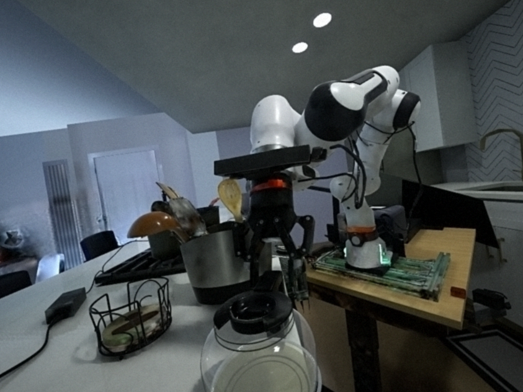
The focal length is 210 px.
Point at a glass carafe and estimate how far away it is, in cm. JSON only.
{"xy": [242, 374], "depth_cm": 18.7}
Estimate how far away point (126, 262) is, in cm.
79.6
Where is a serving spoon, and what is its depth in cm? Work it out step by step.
Pixel: (187, 209)
Endpoints: (175, 197), (200, 235)
Size in pixels = √((200 - 175)² + (235 - 197)²) = 45 px
True size ≈ 9.4 cm
Depth = focal length × true size / size in pixels = 210 × 9.4 / 45 = 43.9 cm
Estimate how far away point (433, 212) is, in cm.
139.6
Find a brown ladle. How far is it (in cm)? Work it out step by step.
Pixel: (160, 218)
Endpoints: (132, 223), (182, 228)
Size in pixels = √((182 - 132)² + (228 - 223)²) = 50 px
True size ≈ 9.0 cm
Depth = focal length × true size / size in pixels = 210 × 9.0 / 50 = 37.8 cm
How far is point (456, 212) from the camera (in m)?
1.314
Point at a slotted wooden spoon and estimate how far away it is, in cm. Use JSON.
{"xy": [237, 201], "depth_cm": 57.9}
